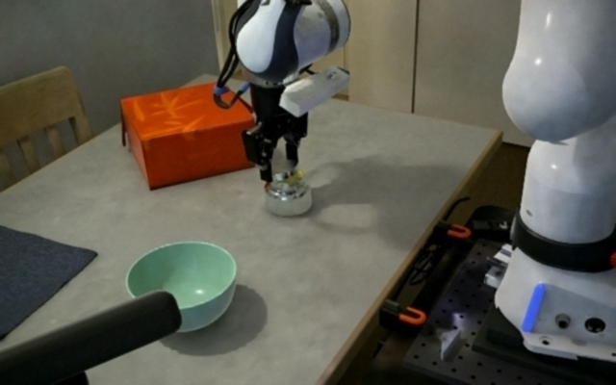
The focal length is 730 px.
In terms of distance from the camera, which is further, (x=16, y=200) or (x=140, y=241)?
(x=16, y=200)

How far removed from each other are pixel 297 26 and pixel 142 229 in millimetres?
471

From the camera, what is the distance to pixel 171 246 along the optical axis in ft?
3.462

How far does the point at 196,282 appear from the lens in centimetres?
106.6

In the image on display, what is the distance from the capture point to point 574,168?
2.645ft

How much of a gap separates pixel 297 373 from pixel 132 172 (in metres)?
0.626

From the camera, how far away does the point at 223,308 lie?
97.9 cm

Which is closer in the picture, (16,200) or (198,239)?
(198,239)

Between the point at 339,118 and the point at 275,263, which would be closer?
the point at 275,263

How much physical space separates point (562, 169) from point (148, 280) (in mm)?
582

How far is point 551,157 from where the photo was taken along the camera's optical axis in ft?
2.708

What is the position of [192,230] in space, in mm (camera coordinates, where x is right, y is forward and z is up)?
(-194, 1215, -64)

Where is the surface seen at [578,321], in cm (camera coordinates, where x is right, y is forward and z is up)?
(32.6, 87.5, -15.6)

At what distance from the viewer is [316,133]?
4.956 feet

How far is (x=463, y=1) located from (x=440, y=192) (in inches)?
68.90

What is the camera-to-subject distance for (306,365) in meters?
0.940

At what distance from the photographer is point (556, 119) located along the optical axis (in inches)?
27.60
